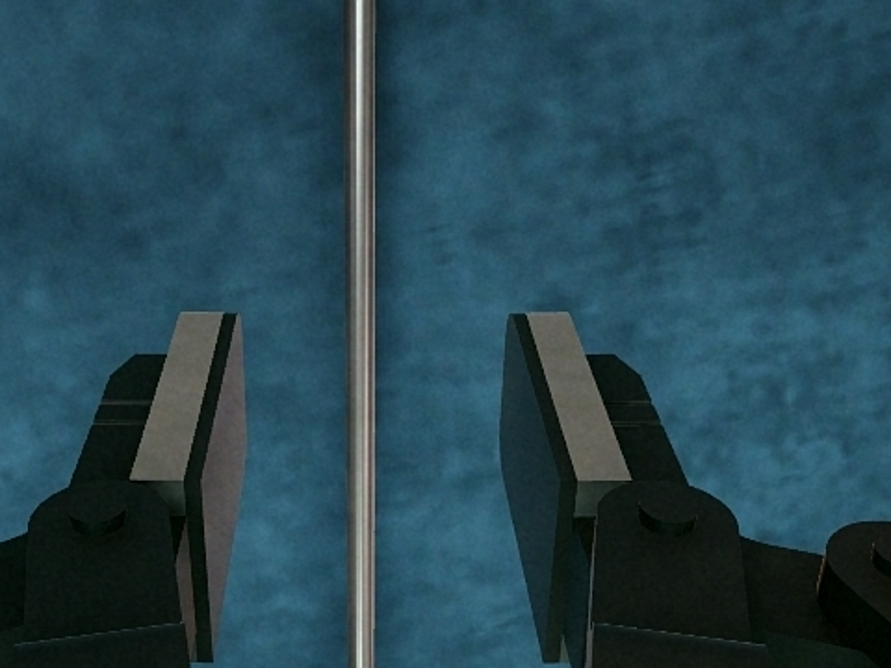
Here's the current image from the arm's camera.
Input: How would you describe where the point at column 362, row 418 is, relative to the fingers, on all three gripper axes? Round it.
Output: Relative to the jaws and in their own frame, the point at column 362, row 418 is 0 centimeters left, 2 centimeters down and 4 centimeters forward.
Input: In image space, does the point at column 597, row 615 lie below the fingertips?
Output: Yes.
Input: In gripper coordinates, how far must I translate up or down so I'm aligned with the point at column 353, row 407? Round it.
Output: For the arm to point straight at the point at column 353, row 407, its up/down shift in the gripper frame is 2 centimeters down.
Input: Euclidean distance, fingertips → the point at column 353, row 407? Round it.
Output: Distance from the claw tips to the point at column 353, row 407 is estimated at 4 centimeters.
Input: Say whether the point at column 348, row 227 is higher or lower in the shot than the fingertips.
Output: In the shot, the point at column 348, row 227 appears higher than the fingertips.
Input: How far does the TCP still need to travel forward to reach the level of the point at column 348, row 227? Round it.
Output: Counting only the direction the gripper points, the point at column 348, row 227 is ahead of the jaw tips by 4 centimeters.
